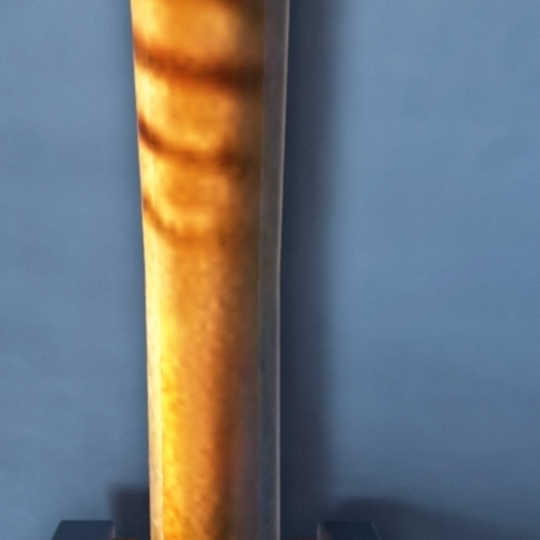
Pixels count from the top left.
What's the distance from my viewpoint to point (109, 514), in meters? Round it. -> 0.08
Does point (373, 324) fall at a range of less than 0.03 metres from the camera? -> No
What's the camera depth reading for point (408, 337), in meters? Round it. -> 0.08
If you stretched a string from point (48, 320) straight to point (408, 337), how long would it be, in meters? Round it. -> 0.03
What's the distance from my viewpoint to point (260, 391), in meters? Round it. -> 0.06
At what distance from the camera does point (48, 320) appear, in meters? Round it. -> 0.08
